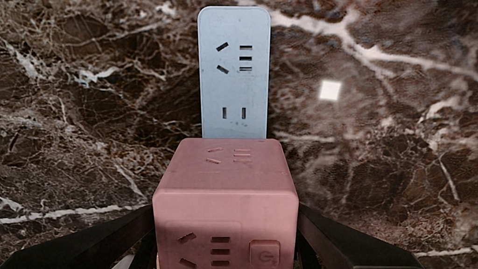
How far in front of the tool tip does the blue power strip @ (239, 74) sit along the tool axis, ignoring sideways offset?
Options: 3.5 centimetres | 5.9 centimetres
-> 5.9 centimetres
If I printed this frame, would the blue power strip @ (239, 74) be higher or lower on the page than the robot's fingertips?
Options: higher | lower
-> higher
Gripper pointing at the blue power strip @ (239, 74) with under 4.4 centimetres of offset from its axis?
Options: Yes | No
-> No
